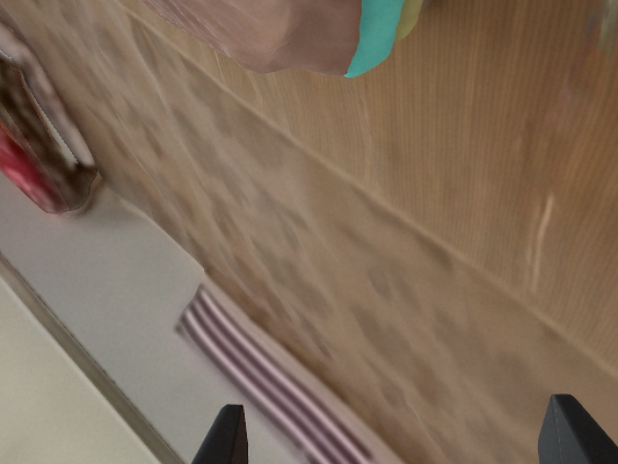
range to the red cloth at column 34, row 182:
1.67 meters
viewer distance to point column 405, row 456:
1.37 meters
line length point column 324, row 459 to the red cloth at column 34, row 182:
0.85 meters
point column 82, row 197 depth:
1.79 meters
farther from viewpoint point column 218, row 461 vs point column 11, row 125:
point column 11, row 125
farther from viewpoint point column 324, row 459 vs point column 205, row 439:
point column 324, row 459
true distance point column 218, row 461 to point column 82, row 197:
1.76 meters
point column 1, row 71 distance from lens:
1.45 meters
